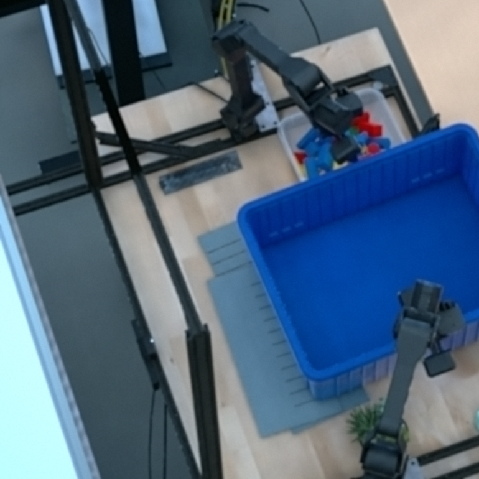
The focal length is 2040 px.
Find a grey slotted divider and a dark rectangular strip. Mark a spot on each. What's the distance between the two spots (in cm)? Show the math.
Grey slotted divider: pixel (246, 331), depth ≈ 451.7 cm
Dark rectangular strip: pixel (184, 178), depth ≈ 468.1 cm
Gap across the image ≈ 36.8 cm
Depth gap = 468.1 − 451.7 = 16.4 cm
Distance = √(gap across the image² + depth gap²) = √(36.8² + 16.4²) = 40.3 cm
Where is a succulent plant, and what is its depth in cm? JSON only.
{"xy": [360, 429], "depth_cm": 431.8}
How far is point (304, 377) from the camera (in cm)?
446.8
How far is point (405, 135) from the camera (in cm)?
475.2
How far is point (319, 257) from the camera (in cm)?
459.1
